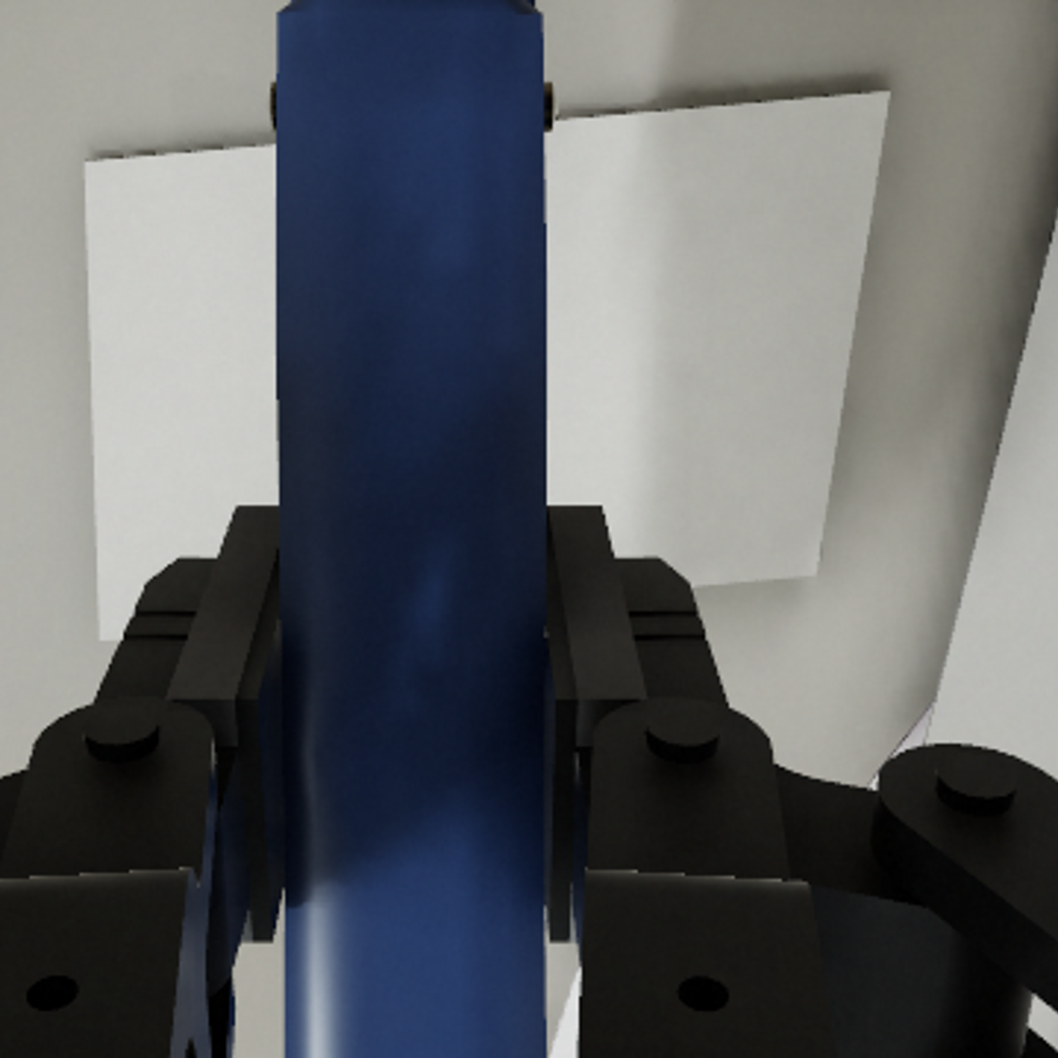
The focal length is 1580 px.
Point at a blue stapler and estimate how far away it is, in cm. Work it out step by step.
Location: (383, 718)
Endpoints: (279, 529), (546, 529)
Size in pixels = 546 - 279 = 267 px
Actual size ~ 2.1 cm
Depth = focal length * actual size / size in pixels = 1580 * 2.1 / 267 = 12.4 cm
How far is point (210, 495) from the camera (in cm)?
22.0
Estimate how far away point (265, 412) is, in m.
0.215
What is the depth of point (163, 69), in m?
0.197
